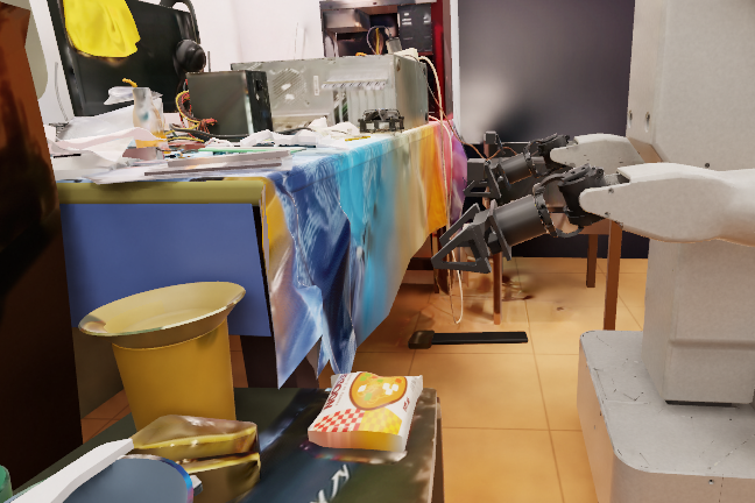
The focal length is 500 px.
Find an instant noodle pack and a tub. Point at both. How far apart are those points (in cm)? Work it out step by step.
Instant noodle pack: pixel (376, 423), depth ≈ 54.9 cm
Tub: pixel (198, 361), depth ≈ 51.4 cm
Difference in the image plane ≈ 19.4 cm
Depth difference = 54.9 − 51.4 = 3.5 cm
Distance = √(difference in the image plane² + depth difference²) = √(19.4² + 3.5²) = 19.7 cm
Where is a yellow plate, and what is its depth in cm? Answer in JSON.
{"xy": [161, 314], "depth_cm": 57.6}
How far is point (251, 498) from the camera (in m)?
0.483
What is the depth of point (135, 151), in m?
0.780
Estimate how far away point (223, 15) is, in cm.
201.4
